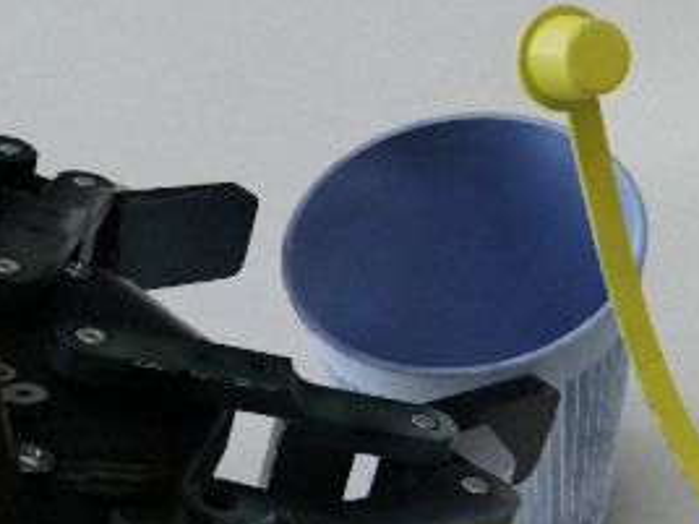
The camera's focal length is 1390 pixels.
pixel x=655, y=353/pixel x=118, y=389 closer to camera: pixel x=655, y=353
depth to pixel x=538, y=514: 13.2 inches
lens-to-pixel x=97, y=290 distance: 10.1 inches
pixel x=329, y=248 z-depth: 13.3 inches
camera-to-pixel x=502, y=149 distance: 13.4 inches
